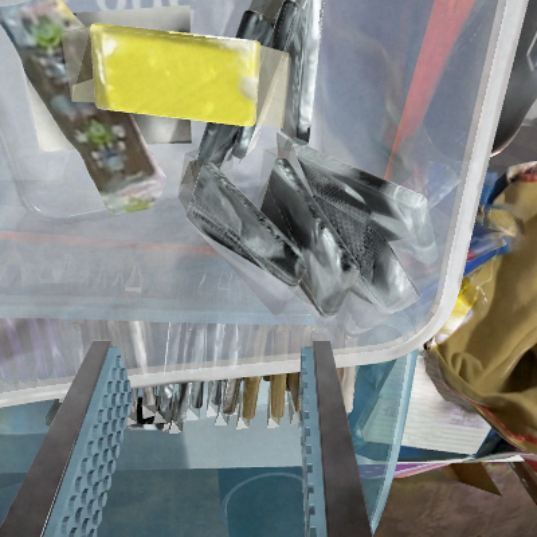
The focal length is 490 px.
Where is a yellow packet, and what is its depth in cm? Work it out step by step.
Location: (247, 69)
Opposite edges: (66, 62), (287, 87)
Size in pixels = sqrt((287 - 66)^2 + (87 - 62)^2) = 222 px
True size: about 9.2 cm
Distance from the camera = focal length * true size / size in pixels = 490 * 9.2 / 222 = 20.3 cm
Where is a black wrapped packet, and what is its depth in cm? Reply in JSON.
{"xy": [330, 239], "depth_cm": 17.6}
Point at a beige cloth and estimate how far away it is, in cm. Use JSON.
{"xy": [508, 312], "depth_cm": 32.5}
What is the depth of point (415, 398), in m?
0.398
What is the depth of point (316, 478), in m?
0.100
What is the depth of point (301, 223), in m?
0.191
